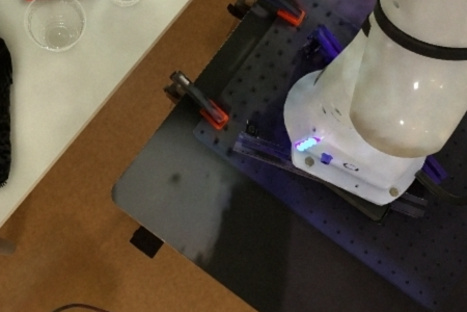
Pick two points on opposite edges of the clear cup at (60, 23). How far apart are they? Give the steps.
Actual size ~ 9.6 cm
Opposite edges: (27, 7), (82, 35)
Size in pixels = sqrt((82 - 27)**2 + (35 - 7)**2) = 62 px
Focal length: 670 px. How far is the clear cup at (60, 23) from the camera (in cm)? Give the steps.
Depth = focal length * actual size / size in pixels = 670 * 9.6 / 62 = 103.7 cm
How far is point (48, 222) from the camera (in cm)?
182.8
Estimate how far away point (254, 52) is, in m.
1.052
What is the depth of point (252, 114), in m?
1.033
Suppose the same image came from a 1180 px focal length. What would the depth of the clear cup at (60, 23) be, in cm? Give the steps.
Depth = focal length * actual size / size in pixels = 1180 * 9.6 / 62 = 182.7 cm
